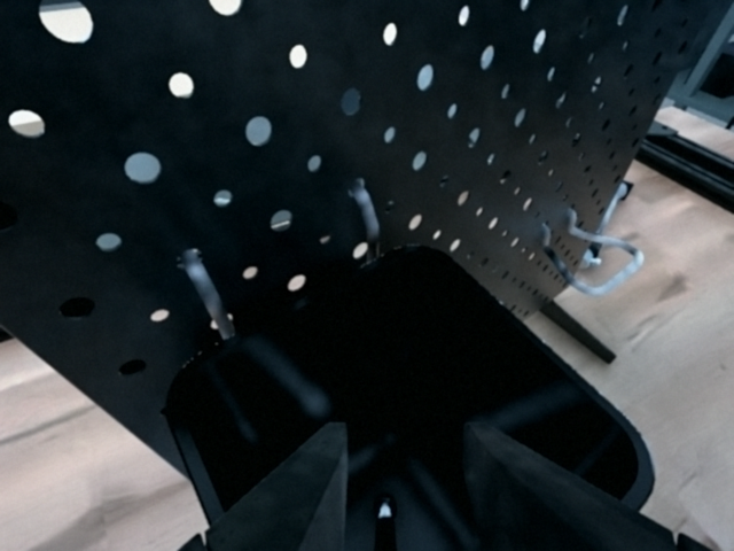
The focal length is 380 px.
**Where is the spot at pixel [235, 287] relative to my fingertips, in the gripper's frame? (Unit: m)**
left: 0.045, up: 0.024, forward: 0.040

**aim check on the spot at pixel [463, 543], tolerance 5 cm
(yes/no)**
No.

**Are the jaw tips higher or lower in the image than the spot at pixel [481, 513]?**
Higher.

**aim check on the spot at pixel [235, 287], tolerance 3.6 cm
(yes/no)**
No.

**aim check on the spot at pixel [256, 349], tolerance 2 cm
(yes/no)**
No.

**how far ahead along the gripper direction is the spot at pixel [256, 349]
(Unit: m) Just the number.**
0.037

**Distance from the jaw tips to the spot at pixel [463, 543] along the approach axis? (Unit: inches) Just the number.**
3.7

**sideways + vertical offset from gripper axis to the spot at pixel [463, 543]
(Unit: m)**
right: 0.039, down: 0.109

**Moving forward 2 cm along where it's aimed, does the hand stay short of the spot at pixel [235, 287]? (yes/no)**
Yes.

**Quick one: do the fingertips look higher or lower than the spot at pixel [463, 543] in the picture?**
Higher.

